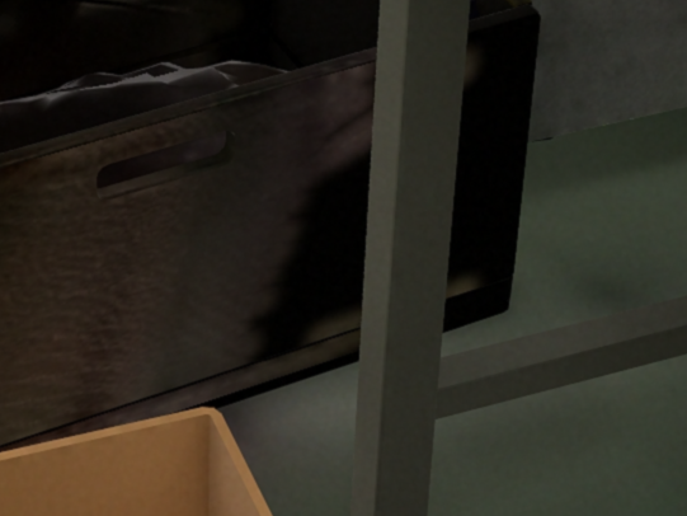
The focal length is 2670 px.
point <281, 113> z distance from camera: 1.84 meters
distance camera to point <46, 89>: 2.23 meters
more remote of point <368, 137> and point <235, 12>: point <235, 12>
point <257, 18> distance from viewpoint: 2.30 meters
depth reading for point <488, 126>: 1.95 meters
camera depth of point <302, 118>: 1.85 meters
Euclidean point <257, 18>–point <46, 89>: 0.20 meters
